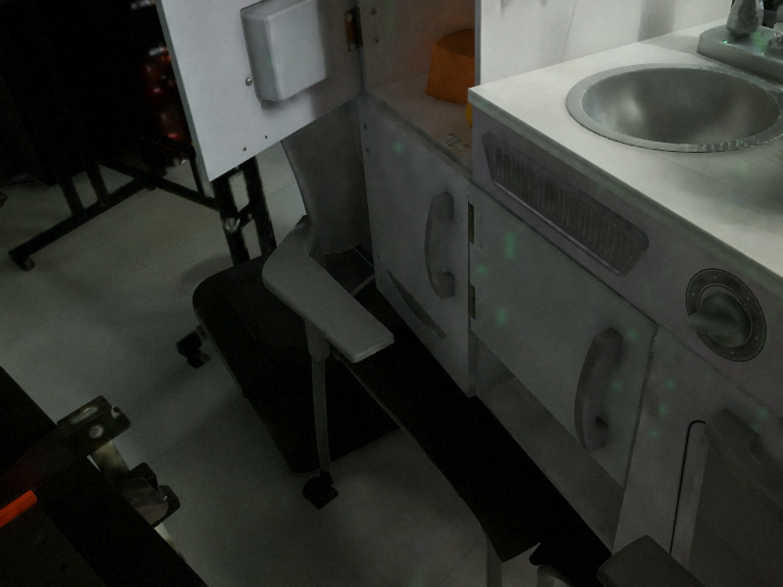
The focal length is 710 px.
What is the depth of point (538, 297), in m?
0.62
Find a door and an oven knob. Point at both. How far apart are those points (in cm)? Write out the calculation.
Door: pixel (545, 308), depth ≈ 61.2 cm
Oven knob: pixel (715, 316), depth ≈ 42.1 cm
Gap across the image ≈ 5.9 cm
Depth gap = 61.2 - 42.1 = 19.1 cm
Distance = √(gap across the image² + depth gap²) = √(5.9² + 19.1²) = 20.0 cm
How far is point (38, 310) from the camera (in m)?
1.85
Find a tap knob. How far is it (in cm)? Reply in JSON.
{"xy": [750, 18], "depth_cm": 59.3}
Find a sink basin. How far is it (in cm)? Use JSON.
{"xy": [661, 104], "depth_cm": 61.2}
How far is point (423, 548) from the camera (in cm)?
124.1
